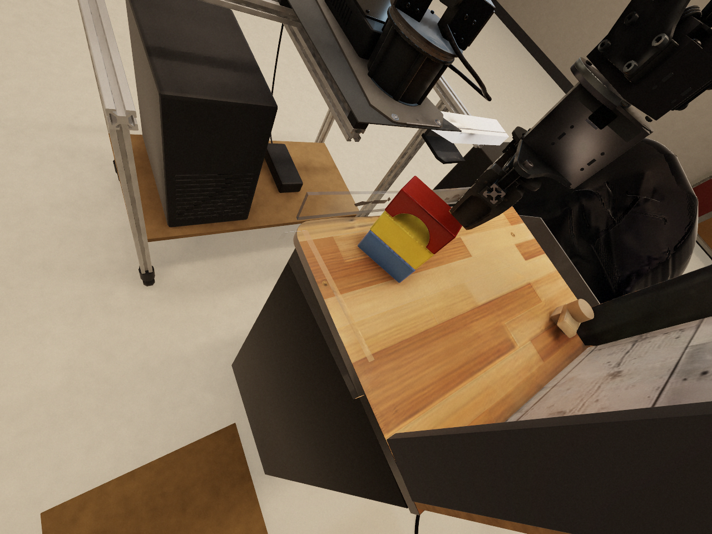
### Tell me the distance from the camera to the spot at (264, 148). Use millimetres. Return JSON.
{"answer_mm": 539}

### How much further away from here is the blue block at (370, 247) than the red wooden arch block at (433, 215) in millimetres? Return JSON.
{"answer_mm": 57}

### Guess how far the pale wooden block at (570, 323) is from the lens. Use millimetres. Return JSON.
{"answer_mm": 377}

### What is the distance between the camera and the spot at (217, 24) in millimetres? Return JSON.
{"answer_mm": 508}

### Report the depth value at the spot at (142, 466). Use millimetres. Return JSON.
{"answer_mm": 559}

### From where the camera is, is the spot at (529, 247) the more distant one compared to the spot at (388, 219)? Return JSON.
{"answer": true}

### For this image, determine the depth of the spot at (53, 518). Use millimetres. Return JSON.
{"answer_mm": 487}

